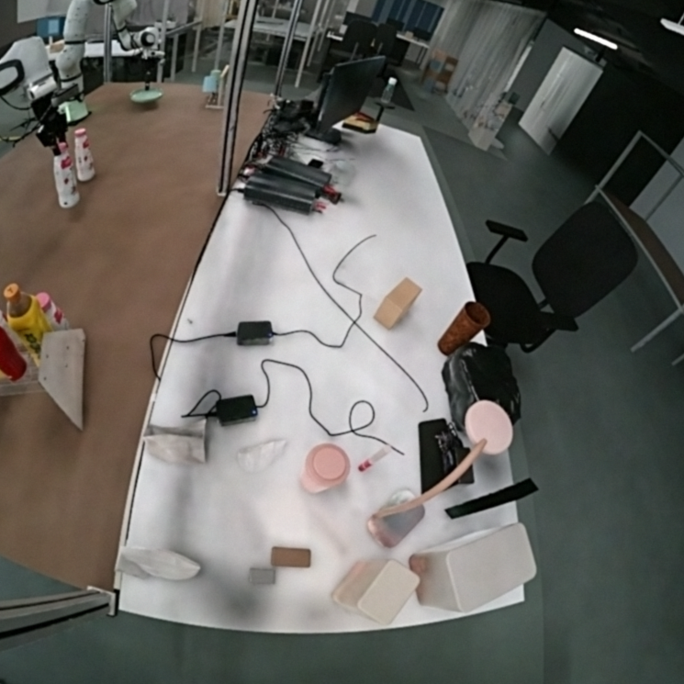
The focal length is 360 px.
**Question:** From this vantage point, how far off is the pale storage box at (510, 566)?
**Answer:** The depth is 21.6 inches.

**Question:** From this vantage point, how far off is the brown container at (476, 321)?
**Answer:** The depth is 37.5 inches.

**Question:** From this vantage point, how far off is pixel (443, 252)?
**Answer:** The depth is 51.3 inches.

